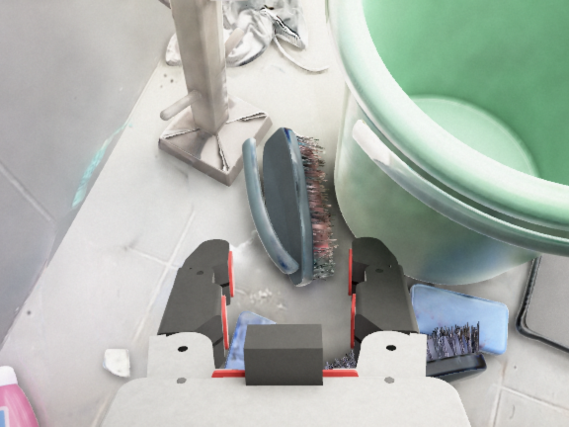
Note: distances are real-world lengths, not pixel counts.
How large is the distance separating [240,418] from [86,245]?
366 mm

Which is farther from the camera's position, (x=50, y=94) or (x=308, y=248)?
(x=308, y=248)

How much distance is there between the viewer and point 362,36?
33.3cm

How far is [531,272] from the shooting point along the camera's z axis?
574mm

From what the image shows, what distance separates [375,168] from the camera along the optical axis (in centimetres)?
42.5

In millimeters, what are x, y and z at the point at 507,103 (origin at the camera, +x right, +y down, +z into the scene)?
(250, -124, 620)

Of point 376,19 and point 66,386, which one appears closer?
point 376,19

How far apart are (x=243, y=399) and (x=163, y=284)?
0.995 ft

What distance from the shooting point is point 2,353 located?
0.530 m

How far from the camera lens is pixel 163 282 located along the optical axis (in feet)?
1.844

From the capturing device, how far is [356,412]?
0.266 metres

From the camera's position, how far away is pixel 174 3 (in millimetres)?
407

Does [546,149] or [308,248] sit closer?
[308,248]

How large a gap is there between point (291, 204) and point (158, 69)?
252 millimetres

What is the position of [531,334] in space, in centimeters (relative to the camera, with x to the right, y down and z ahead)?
(24.5, 12.0, 54.6)

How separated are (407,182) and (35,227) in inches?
14.20

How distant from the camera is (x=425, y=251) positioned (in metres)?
0.481
